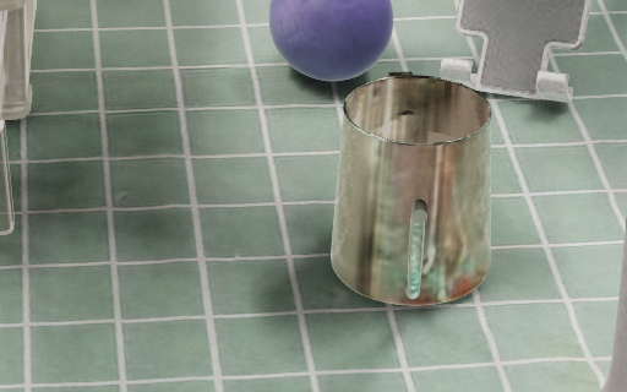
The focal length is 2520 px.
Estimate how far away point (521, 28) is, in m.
1.272
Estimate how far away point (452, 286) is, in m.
1.093
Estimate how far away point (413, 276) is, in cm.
105.7
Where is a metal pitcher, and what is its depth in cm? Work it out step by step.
Location: (383, 206)
Edge pixels: (410, 306), (412, 72)
Size in the image = √((412 - 410)² + (306 - 72)²) = 234 px
Actual size ≈ 10.5 cm
Distance = focal length · actual size / size in the image = 2520 · 10.5 / 234 = 113.1 cm
